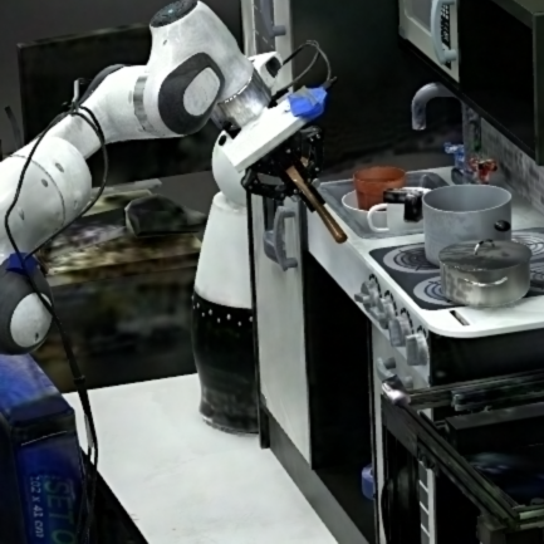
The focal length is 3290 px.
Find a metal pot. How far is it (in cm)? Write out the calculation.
Position in the image: (464, 284)
Edges: (441, 280), (530, 281)
Size in the image = sqrt((530 - 441)^2 + (281 - 280)^2) = 89 px
Physical size: about 11.3 cm
Distance = focal length * physical size / size in the image = 3290 * 11.3 / 89 = 417.7 cm
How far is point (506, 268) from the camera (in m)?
4.158
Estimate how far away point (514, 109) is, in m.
4.316
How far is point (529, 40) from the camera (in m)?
4.406
